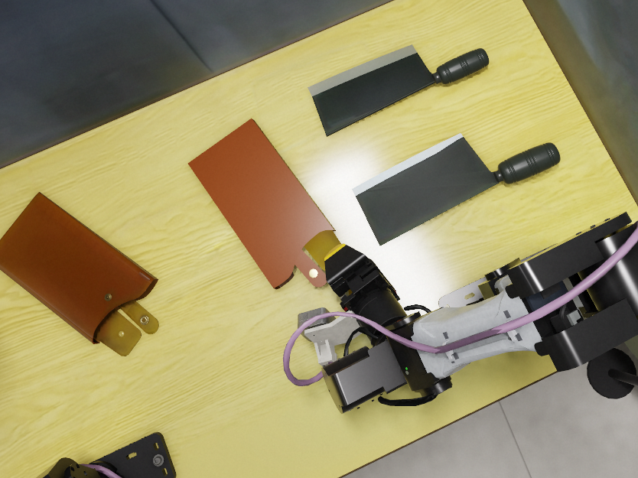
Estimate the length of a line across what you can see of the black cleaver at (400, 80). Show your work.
Physical size ≈ 7.5 cm
Endpoints: (388, 53), (407, 96)
Size in the image = sqrt((407 - 388)^2 + (96 - 53)^2) = 47 px
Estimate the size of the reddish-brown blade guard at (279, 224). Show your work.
Physical size ≈ 26.8 cm
Endpoints: (220, 140), (323, 285)
Size in the image = sqrt((323 - 220)^2 + (285 - 140)^2) = 178 px
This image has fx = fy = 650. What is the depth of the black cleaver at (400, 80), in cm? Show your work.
Distance from the camera = focal length * physical size / size in the image = 650 * 7.5 / 47 = 103.7 cm
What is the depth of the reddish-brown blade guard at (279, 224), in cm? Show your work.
Distance from the camera = focal length * physical size / size in the image = 650 * 26.8 / 178 = 97.9 cm
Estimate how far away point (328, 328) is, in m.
0.822
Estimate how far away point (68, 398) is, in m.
0.909
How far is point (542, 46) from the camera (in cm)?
101.6
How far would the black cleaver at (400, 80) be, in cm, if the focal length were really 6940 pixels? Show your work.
Distance from the camera = focal length * physical size / size in the image = 6940 * 7.5 / 47 = 1107.4 cm
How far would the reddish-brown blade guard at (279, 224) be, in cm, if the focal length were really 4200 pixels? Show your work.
Distance from the camera = focal length * physical size / size in the image = 4200 * 26.8 / 178 = 632.4 cm
